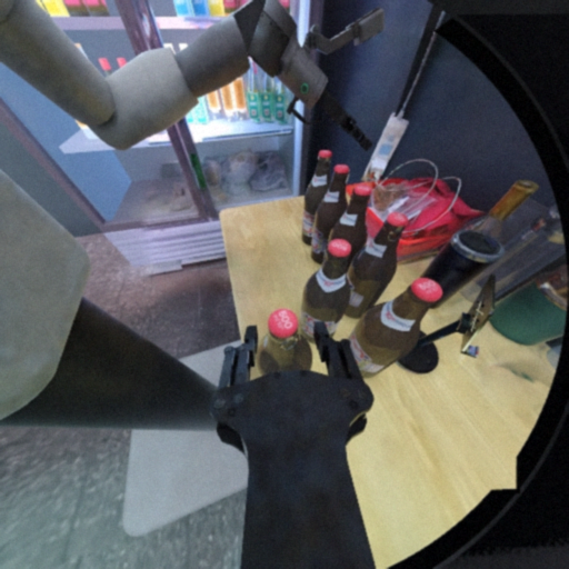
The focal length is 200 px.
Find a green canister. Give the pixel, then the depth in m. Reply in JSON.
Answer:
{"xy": [515, 317], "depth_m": 0.379}

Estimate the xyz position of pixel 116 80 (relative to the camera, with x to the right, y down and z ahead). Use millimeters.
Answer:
(-273, -331, 317)

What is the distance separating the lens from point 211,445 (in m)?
0.661

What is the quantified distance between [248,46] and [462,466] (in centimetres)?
79.5

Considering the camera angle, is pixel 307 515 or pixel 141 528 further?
pixel 141 528

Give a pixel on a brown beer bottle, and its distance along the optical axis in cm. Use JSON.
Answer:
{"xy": [385, 340], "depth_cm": 24.6}

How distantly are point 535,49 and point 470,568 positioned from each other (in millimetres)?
25

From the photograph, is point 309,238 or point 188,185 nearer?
point 309,238

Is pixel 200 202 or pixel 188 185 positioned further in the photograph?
pixel 200 202

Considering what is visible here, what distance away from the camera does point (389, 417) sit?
325 millimetres

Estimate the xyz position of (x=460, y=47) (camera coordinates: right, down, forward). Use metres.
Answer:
(0.009, -0.012, 0.010)

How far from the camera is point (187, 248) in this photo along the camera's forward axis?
1.324 meters

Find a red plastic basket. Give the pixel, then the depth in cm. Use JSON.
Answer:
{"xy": [403, 248], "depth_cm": 49.1}

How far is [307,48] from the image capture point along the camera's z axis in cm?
35.0

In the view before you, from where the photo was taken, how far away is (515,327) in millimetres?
383

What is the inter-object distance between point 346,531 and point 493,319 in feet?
1.807

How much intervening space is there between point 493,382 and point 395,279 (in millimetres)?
260

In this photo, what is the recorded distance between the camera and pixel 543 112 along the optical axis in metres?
0.010

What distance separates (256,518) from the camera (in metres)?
0.069

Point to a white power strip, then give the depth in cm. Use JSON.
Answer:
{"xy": [393, 137], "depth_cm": 55.2}

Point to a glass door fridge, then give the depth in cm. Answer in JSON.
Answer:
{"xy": [187, 246], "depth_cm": 130.6}

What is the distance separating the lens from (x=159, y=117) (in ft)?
1.150
